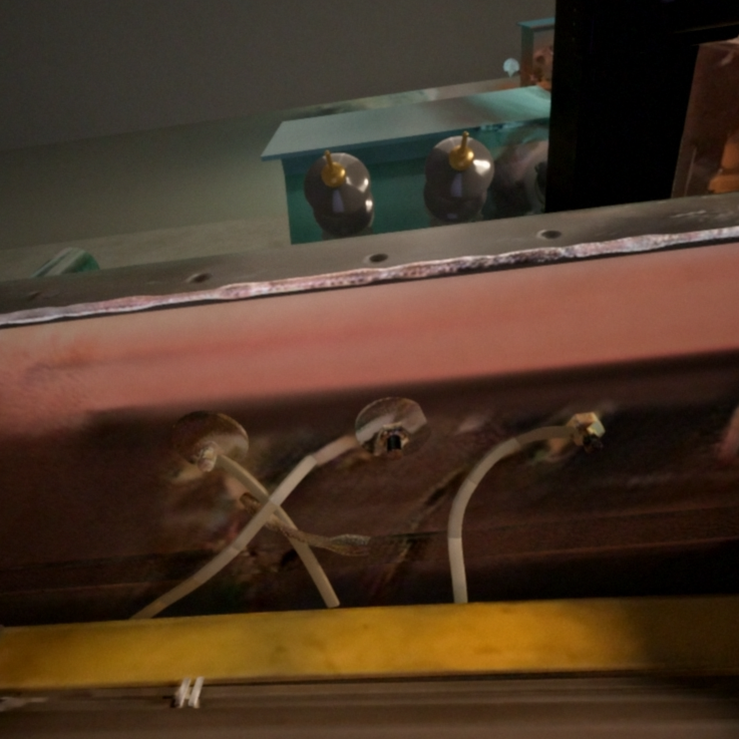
Looking at this photo, is pixel (466, 486) or pixel (641, 114) farther from where the picture was taken?
A) pixel (641, 114)
B) pixel (466, 486)
A)
Quick one: how much further out is pixel (568, 12) than pixel (605, 48)?
A) 19.1 cm
B) 10.3 cm
B)
How far is pixel (588, 76) from me, looking through this camera?
A) 117.1 cm
B) 74.2 cm
B)
What depth does the camera see pixel (645, 136) at?
A) 78.1 cm
B) 139.3 cm
A)
is pixel (667, 67) closer than 30 cm to the camera
A) Yes
B) No
B)
Calculate the distance from pixel (568, 12) to pixel (641, 114).
A) 18.1 cm
B) 37.1 cm
C) 8.8 cm
A)
